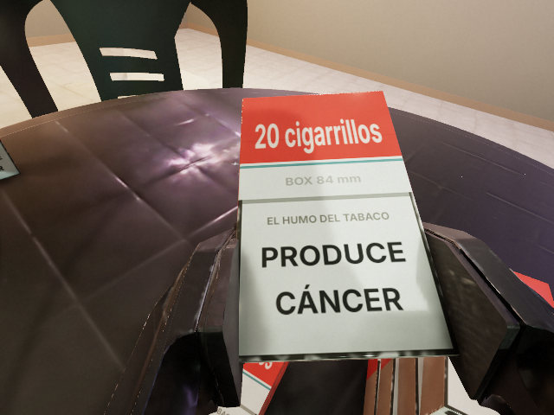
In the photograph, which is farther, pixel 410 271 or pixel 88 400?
pixel 88 400

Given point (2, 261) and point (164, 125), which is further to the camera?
point (164, 125)

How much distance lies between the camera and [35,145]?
0.36 meters

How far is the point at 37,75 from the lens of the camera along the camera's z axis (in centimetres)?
59.8

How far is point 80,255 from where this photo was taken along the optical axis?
0.25m

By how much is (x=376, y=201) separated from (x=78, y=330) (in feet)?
0.75

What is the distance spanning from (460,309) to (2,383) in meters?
0.26

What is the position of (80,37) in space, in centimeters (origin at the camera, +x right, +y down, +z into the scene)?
(-43.2, -37.3, 63.5)

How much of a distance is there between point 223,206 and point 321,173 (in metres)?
0.23

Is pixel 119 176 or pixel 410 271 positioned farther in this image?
pixel 119 176

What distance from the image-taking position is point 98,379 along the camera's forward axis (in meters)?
0.19

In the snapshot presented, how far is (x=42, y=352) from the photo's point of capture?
0.20 m

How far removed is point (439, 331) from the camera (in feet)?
0.23

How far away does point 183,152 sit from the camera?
1.259 feet

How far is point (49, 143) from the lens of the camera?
37.1 centimetres

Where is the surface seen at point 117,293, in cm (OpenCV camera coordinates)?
(-12.7, 6.8, 23.0)

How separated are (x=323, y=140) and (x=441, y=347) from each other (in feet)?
0.23
